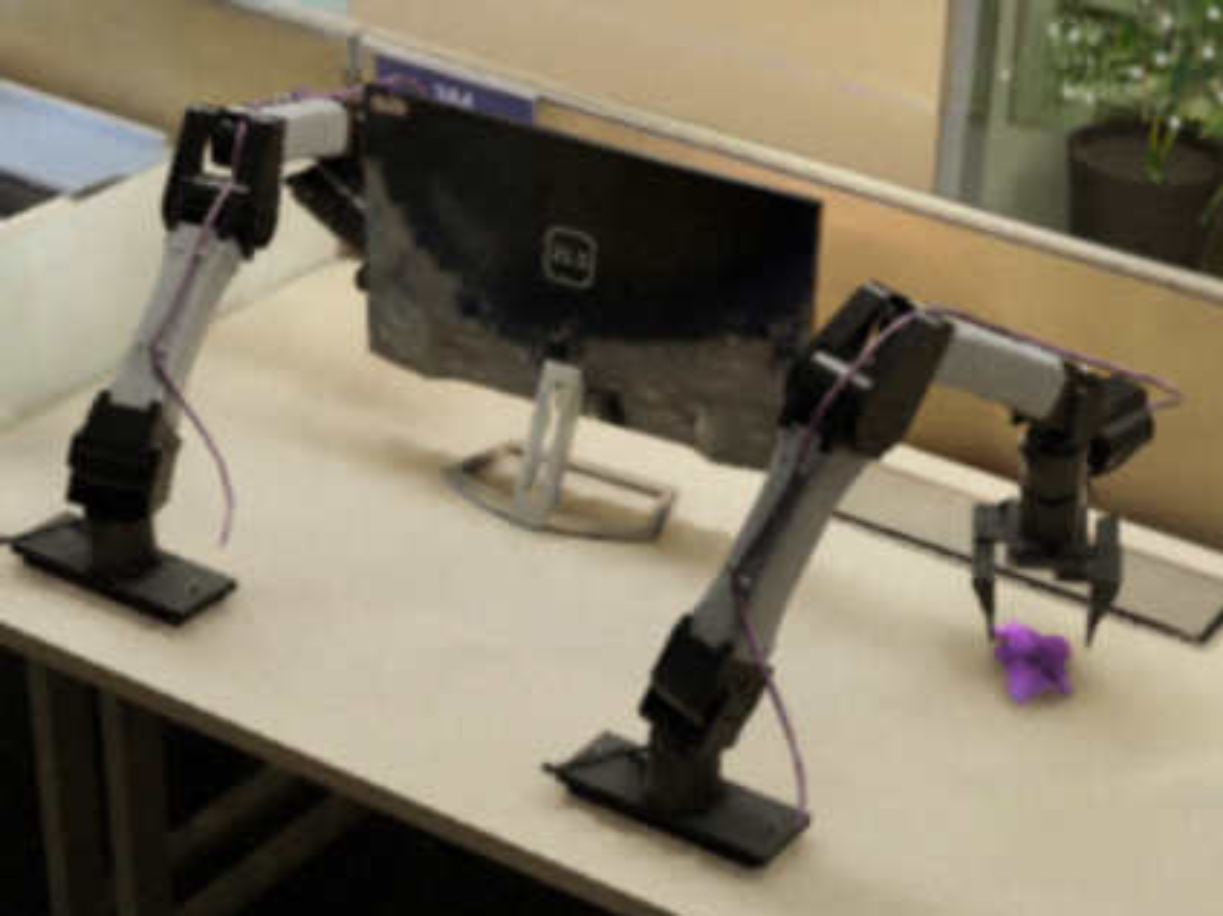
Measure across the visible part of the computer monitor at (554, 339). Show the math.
Physical size: about 39.2 cm
Endpoints: (507, 522), (607, 141)
Size in the image = sqrt((607 - 507)^2 + (522 - 141)^2) = 394 px
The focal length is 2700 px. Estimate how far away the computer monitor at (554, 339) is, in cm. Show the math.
Depth = focal length * physical size / size in the image = 2700 * 39.2 / 394 = 268.6 cm
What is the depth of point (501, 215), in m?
2.602
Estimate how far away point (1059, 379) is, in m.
2.319
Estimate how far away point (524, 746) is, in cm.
234.7
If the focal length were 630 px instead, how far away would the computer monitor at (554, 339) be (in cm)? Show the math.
Depth = focal length * physical size / size in the image = 630 * 39.2 / 394 = 62.7 cm
